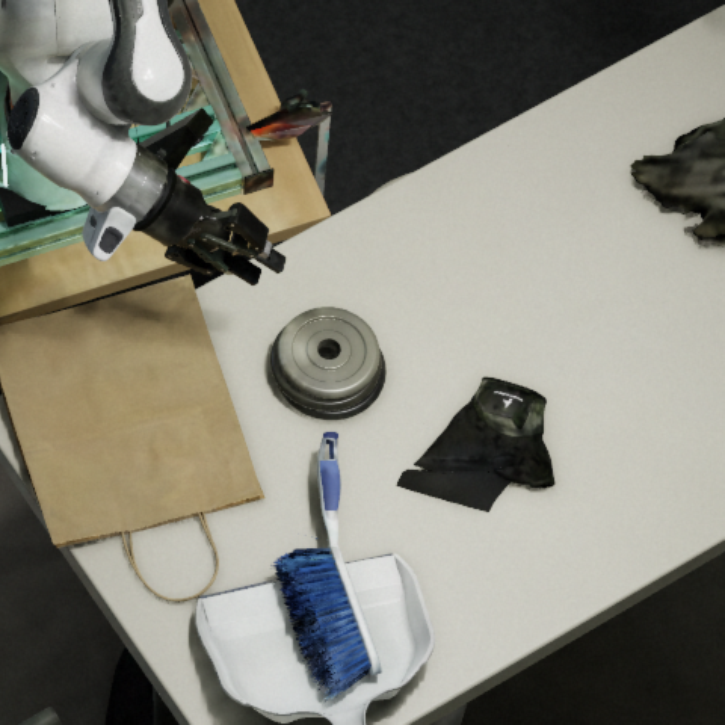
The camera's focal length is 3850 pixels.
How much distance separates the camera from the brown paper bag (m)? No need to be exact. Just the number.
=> 4.5
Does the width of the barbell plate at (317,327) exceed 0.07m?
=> Yes
